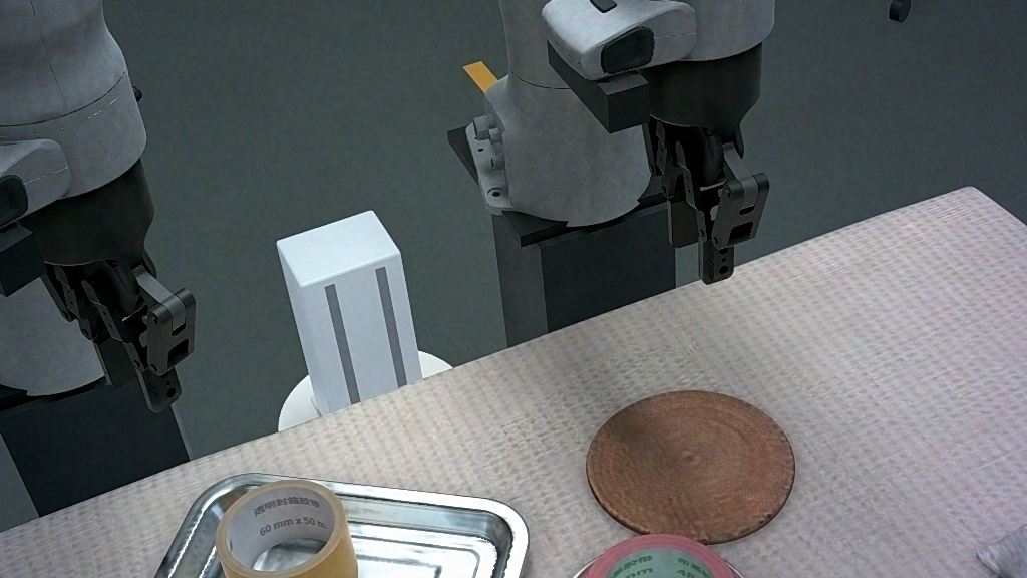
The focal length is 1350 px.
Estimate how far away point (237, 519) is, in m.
0.957
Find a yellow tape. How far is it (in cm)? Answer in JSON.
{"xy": [299, 499], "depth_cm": 97.5}
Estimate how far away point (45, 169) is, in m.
0.675
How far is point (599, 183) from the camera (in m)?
1.249
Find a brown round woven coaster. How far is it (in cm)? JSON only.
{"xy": [664, 479], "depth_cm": 101.3}
